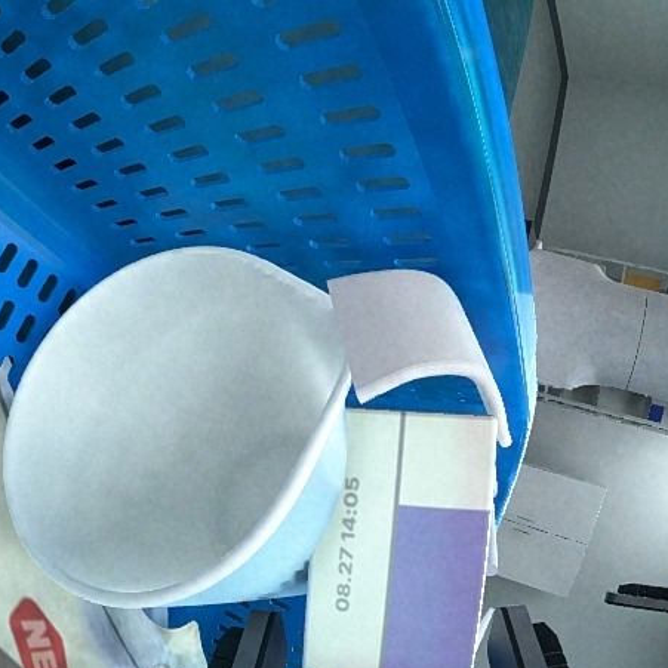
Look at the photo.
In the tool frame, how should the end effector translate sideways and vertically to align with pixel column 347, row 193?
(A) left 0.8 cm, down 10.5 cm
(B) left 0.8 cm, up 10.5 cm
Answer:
(B)
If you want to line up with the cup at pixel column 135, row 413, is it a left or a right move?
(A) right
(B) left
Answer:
(B)
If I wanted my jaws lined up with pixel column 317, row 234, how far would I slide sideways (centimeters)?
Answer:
left 1.5 cm
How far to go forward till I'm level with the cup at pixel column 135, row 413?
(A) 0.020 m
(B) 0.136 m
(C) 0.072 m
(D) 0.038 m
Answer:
(D)
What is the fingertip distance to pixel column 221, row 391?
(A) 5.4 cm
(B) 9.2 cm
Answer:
(B)
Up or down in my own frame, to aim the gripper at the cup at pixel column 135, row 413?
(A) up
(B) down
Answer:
(A)
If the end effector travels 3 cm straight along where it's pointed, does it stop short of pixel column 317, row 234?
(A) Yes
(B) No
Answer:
(B)
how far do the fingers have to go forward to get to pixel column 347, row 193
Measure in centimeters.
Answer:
0.6 cm
